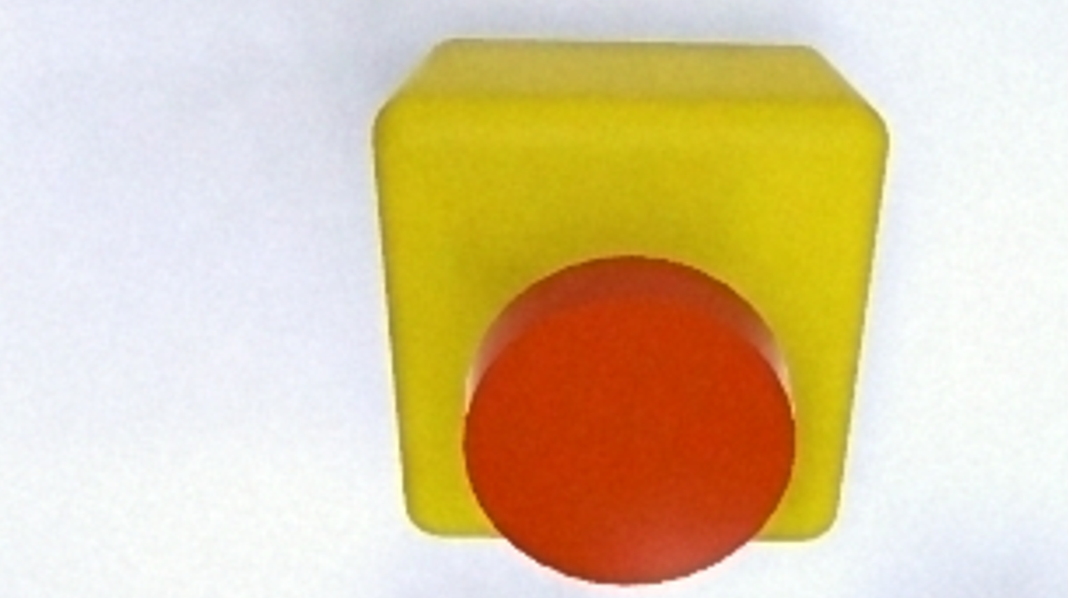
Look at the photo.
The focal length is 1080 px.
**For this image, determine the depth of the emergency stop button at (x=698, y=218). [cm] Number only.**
14.5

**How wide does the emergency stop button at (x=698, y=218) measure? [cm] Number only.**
6.7

